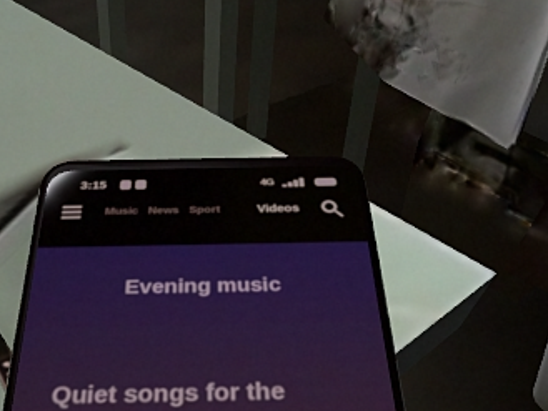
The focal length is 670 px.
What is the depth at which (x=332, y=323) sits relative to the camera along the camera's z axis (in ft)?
0.44

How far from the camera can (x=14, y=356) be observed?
125mm

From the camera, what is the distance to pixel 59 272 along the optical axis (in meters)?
0.14

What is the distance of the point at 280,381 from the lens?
12.5 cm

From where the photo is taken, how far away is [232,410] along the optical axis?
0.12m

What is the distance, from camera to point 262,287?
0.448ft

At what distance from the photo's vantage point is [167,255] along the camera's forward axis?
0.14 m

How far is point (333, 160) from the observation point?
158 millimetres

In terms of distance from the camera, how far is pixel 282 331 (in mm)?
131
